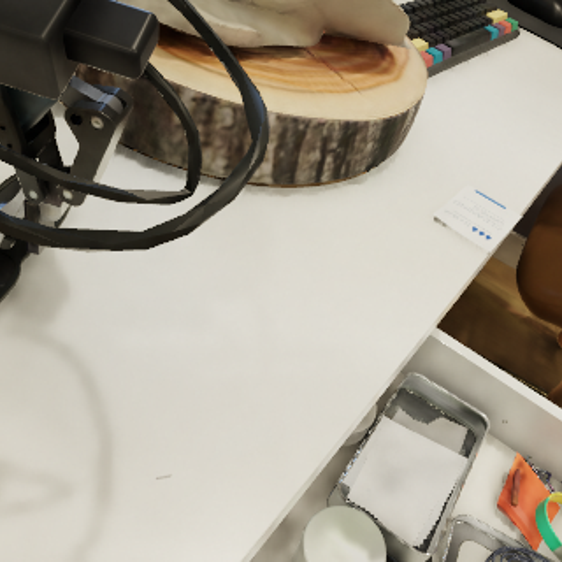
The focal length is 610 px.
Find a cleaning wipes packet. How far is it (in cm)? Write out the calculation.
Position in the image: (487, 225)
Endpoints: (451, 198), (505, 235)
Size in pixels = sqrt((505 - 451)**2 + (235 - 198)**2) = 65 px
Real size ~ 5.4 cm
Distance from the camera = focal length * real size / size in pixels = 610 * 5.4 / 65 = 50.7 cm
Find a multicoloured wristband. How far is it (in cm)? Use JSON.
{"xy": [545, 531], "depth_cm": 45.9}
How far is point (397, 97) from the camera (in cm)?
49.7
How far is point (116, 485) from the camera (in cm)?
27.9
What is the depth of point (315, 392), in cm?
34.3
